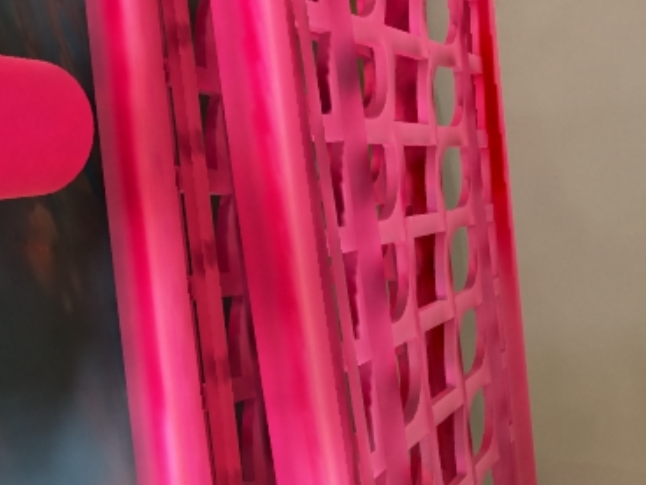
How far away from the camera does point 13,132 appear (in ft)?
0.56

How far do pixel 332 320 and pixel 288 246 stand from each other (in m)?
0.03

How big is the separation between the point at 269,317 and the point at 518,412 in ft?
0.79

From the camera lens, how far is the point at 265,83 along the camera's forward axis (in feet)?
0.78

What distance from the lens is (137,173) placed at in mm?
260

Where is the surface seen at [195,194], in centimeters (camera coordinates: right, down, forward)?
(-3.4, -1.3, 28.6)

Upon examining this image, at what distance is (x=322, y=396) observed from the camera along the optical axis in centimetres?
24.6

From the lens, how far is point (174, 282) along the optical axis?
0.893 feet

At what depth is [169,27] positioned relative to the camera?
28.5 centimetres

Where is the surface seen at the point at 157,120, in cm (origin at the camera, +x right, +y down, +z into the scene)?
(-4.2, -3.1, 27.4)

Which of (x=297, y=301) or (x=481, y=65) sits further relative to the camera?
(x=481, y=65)

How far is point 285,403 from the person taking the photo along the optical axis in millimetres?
237

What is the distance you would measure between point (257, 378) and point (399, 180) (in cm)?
7.5

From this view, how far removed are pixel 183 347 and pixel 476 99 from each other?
0.22 metres

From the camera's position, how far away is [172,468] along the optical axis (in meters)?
0.26

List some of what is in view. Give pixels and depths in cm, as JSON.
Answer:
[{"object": "pink grid shelf", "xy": [309, 336], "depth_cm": 24.2}]

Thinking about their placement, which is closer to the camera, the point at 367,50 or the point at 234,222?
the point at 234,222
